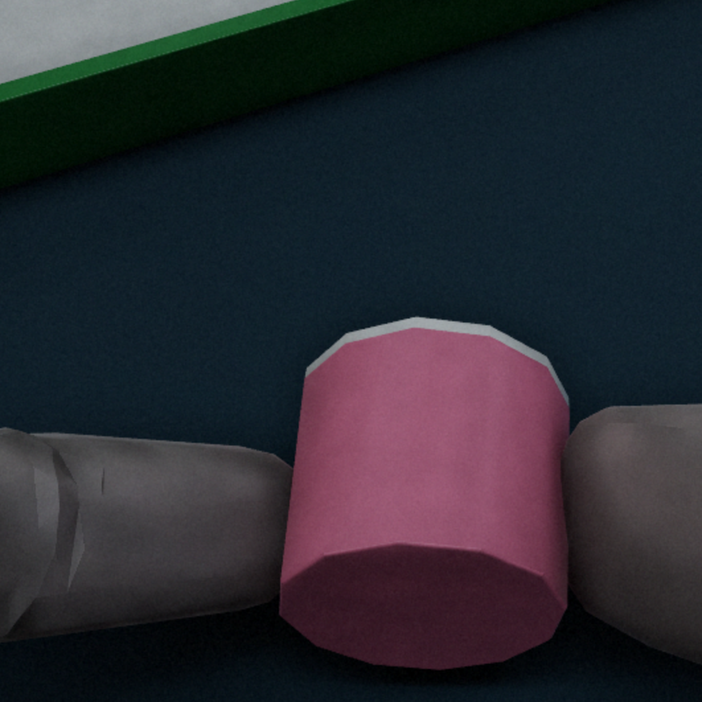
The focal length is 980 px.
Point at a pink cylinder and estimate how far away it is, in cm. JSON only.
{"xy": [376, 547], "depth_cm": 7.5}
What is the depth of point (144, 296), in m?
0.122
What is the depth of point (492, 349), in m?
0.088
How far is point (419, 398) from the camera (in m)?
0.083
